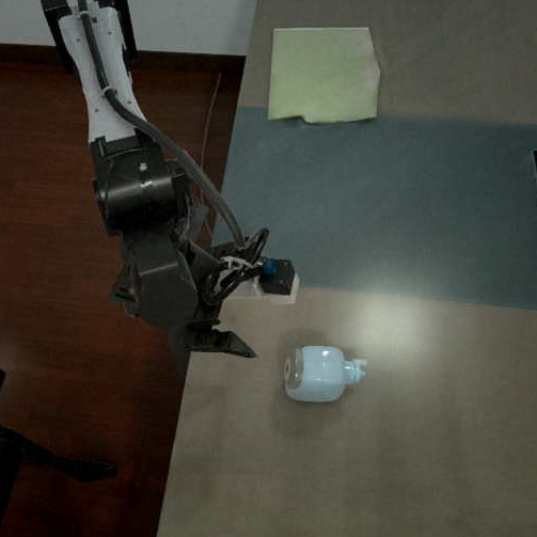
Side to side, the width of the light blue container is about 0.107 metres.
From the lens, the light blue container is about 0.707 metres away.
